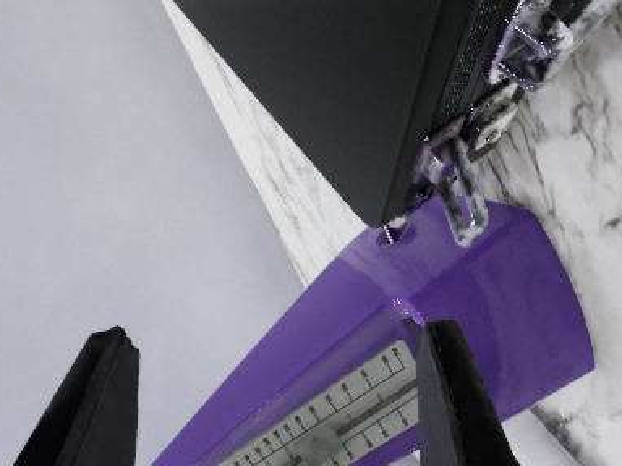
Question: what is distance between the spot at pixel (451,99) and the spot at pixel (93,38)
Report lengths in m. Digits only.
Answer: 0.483

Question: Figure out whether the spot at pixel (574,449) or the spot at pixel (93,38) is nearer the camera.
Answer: spot at pixel (574,449)

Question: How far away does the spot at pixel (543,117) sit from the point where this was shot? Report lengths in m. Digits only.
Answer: 0.229

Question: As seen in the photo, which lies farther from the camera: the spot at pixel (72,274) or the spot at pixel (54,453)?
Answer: spot at pixel (72,274)

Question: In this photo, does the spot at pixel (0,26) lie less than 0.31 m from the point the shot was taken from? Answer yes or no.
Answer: no

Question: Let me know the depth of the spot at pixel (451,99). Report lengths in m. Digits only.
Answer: 0.181

